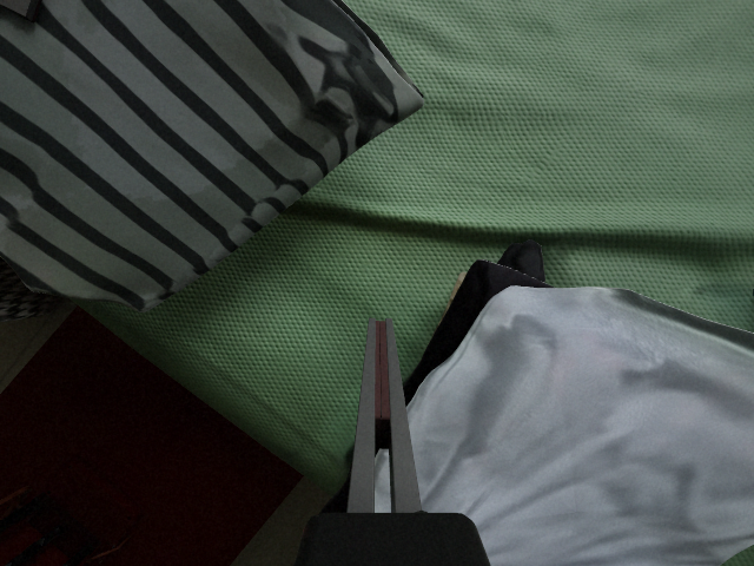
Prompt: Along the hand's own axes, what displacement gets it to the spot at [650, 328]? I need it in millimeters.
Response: 208 mm right, 34 mm down, 47 mm forward

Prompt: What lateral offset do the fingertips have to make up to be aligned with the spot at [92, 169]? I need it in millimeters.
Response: 207 mm left

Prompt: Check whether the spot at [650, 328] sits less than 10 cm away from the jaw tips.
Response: no

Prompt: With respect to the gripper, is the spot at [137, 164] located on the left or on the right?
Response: left

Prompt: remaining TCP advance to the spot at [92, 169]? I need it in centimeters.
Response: 9.4 cm

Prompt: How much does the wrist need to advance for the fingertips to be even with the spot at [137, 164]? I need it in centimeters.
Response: 10.1 cm

